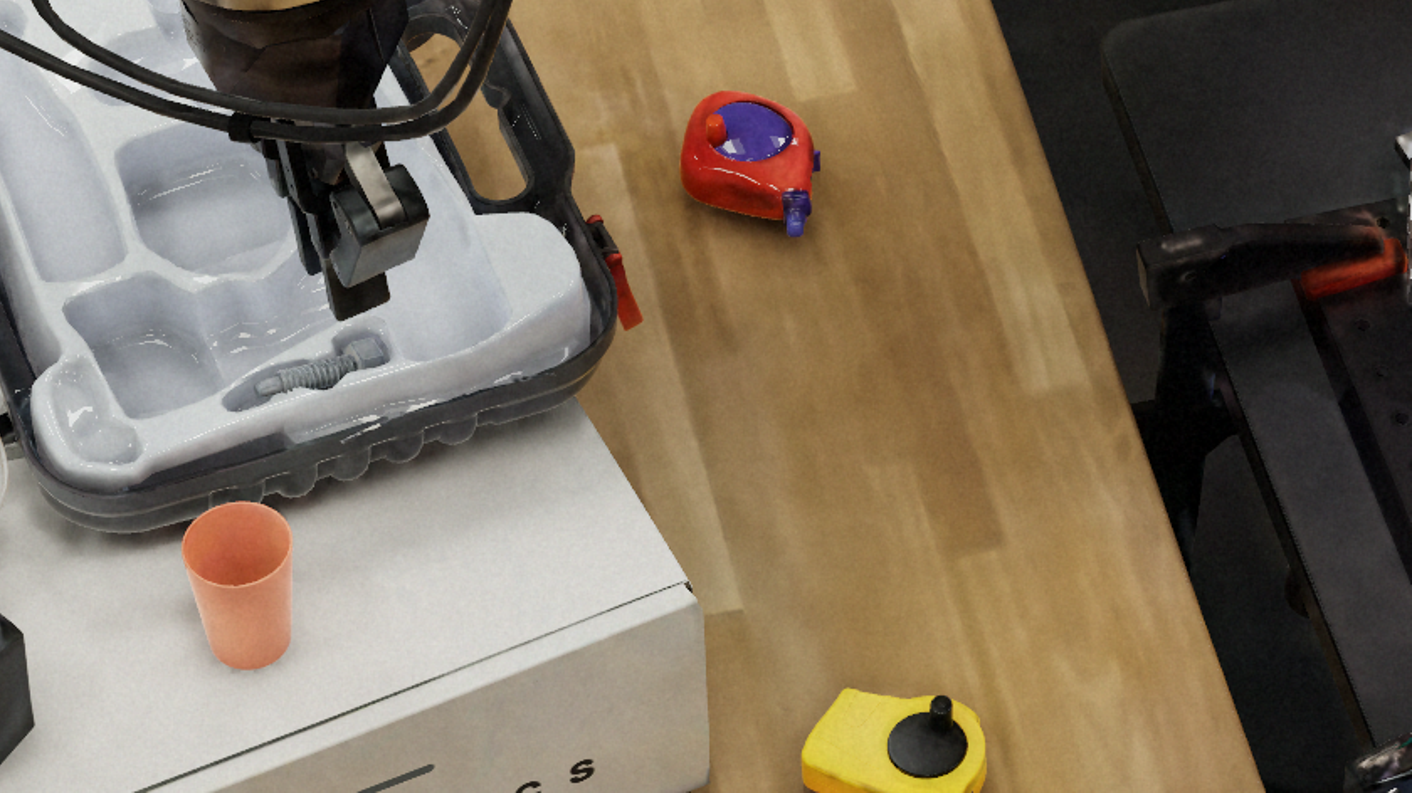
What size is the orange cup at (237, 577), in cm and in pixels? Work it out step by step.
True size ≈ 6.1 cm
Opposite edges: (237, 502), (237, 668)
Size in pixels = 668 − 502 = 166 px
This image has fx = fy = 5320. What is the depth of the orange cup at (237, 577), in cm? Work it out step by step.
Depth = focal length × true size / size in pixels = 5320 × 6.1 / 166 = 195.5 cm
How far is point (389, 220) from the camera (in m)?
1.782
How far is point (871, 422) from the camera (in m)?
2.139
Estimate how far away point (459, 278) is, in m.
2.006
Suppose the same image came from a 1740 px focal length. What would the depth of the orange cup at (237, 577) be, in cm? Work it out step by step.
Depth = focal length × true size / size in pixels = 1740 × 6.1 / 166 = 63.9 cm
